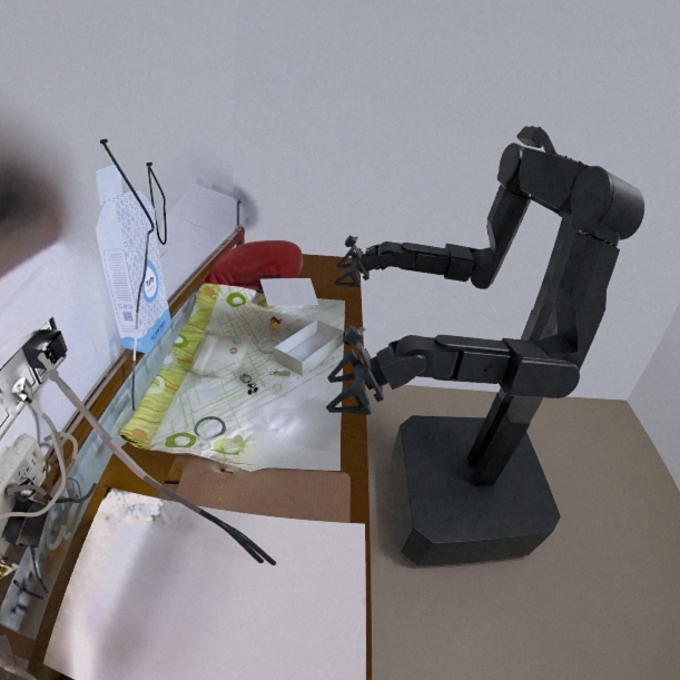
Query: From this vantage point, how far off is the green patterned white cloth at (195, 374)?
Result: Approximately 91.3 cm.
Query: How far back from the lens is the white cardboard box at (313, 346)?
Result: Approximately 105.2 cm.
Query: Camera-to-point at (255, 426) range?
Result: Approximately 78.4 cm.
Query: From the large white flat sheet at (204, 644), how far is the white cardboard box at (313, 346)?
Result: Approximately 82.2 cm.
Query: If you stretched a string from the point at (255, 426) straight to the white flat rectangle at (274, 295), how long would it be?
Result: Approximately 55.0 cm.
